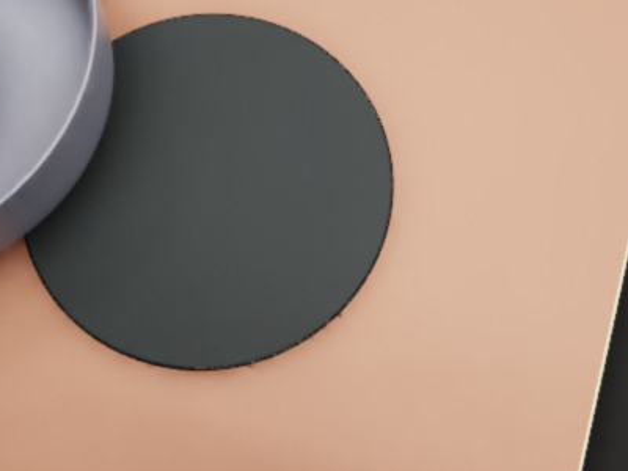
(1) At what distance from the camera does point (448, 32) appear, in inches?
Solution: 9.8 in
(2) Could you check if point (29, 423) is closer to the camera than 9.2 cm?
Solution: no
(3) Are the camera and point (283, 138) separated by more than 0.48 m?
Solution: no
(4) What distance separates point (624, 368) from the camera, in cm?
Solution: 23.7 cm
